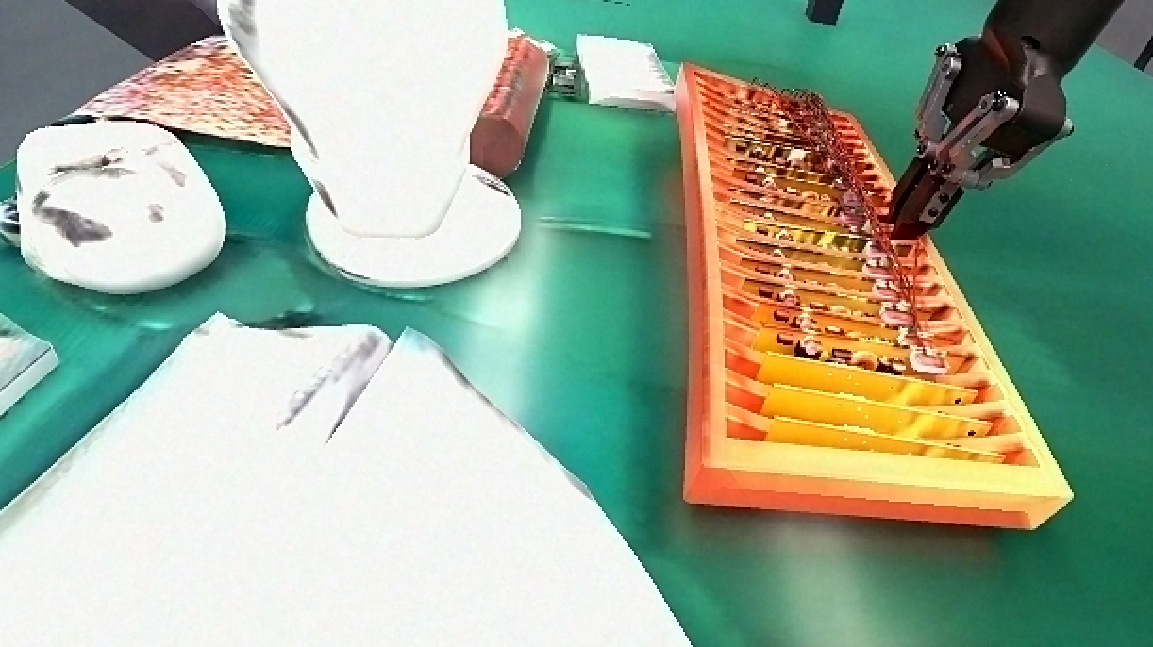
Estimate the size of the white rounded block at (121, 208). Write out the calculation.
Physical size ≈ 8.5 cm
Opposite edges: (121, 122), (121, 294)
Size in pixels = 294 - 122 = 172 px
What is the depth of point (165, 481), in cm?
22.2
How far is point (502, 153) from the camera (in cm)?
42.2
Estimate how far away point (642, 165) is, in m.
0.49
